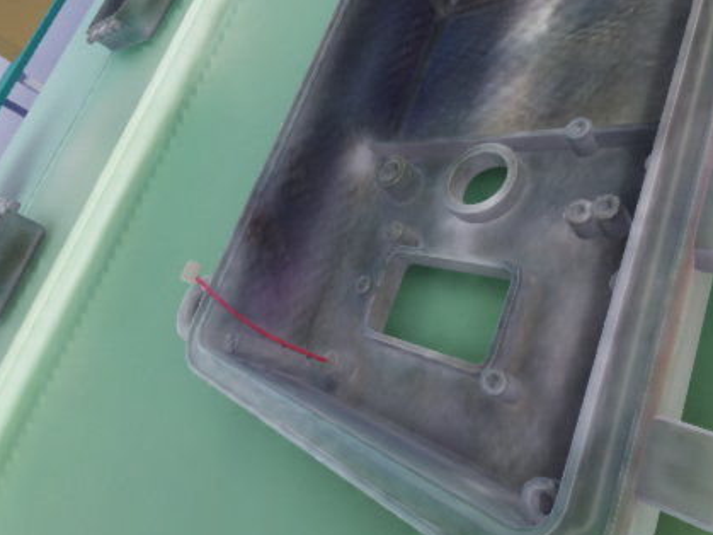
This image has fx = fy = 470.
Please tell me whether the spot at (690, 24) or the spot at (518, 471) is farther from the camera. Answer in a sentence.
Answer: Between the spot at (690, 24) and the spot at (518, 471), the one lying at greater depth is the spot at (518, 471).
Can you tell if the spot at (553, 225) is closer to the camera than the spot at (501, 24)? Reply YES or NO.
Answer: YES.
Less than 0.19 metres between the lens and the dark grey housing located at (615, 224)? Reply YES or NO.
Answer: YES.
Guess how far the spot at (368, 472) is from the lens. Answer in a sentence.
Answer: Looking through the camera, the spot at (368, 472) is about 0.069 metres away.
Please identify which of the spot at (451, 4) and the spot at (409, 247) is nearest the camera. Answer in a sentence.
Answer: Looking at the spot at (451, 4) and the spot at (409, 247), what sits nearer the lens is the spot at (409, 247).
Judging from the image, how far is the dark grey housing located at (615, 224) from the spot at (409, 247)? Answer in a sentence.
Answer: The dark grey housing located at (615, 224) and the spot at (409, 247) sit about 0.043 metres from each other.
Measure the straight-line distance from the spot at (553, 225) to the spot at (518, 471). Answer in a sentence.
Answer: The spot at (553, 225) and the spot at (518, 471) are 0.047 metres apart.
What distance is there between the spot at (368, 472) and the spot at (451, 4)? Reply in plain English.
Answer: Straight-line distance, the spot at (368, 472) to the spot at (451, 4): 0.139 metres.
